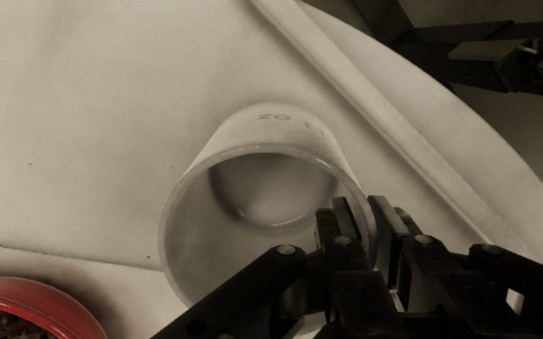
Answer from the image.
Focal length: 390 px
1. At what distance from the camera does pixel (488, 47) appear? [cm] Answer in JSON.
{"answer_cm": 28.7}
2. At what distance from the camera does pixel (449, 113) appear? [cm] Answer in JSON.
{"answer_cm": 23.2}
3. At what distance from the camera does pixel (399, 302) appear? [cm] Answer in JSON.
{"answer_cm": 13.0}
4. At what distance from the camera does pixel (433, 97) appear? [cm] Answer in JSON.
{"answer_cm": 22.9}
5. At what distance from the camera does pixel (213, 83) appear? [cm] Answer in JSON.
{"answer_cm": 22.2}
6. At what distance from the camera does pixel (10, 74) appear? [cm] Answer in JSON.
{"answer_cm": 22.0}
